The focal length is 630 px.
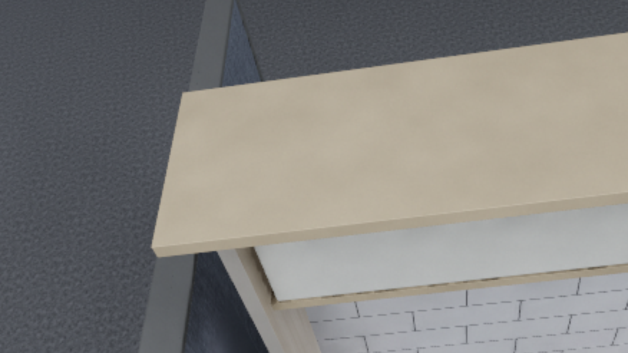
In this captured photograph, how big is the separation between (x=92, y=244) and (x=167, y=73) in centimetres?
71.7

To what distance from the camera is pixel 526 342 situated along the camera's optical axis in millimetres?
620

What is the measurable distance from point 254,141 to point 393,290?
0.154 metres

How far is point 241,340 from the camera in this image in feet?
2.634

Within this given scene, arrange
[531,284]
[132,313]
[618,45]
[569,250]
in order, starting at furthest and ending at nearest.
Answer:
[132,313]
[531,284]
[569,250]
[618,45]

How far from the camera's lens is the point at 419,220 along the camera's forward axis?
0.292m

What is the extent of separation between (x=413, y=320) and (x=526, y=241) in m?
0.224

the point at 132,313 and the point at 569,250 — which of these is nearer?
the point at 569,250

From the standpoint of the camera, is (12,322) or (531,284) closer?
(531,284)

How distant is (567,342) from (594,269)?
24.8cm

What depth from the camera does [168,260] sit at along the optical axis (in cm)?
66.6

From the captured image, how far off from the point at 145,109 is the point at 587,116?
193.1 centimetres

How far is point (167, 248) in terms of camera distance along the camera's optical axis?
0.307m

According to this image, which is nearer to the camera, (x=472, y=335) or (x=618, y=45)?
(x=618, y=45)

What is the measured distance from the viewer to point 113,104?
2.154 m

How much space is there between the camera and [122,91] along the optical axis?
86.35 inches

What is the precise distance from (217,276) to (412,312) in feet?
0.854

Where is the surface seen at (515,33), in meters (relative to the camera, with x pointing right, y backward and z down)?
(0.662, -2.032, -0.468)

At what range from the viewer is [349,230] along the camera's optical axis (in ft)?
0.974

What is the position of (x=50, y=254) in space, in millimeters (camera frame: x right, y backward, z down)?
(-717, -1759, 214)

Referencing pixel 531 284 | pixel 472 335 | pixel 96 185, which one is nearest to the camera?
pixel 531 284

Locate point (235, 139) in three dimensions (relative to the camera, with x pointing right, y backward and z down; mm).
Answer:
(-42, -345, -20)

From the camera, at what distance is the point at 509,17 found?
209.2cm
